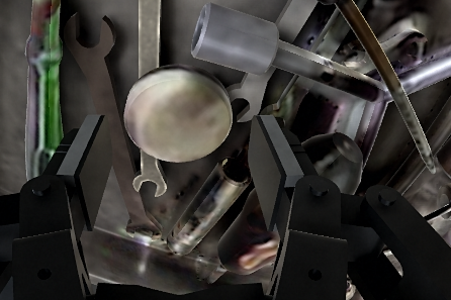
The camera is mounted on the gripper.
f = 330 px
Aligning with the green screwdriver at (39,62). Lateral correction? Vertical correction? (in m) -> 0.051 left / 0.028 up
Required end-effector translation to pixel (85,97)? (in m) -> 0.041 left / 0.005 up / 0.027 forward
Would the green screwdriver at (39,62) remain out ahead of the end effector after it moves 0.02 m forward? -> No.
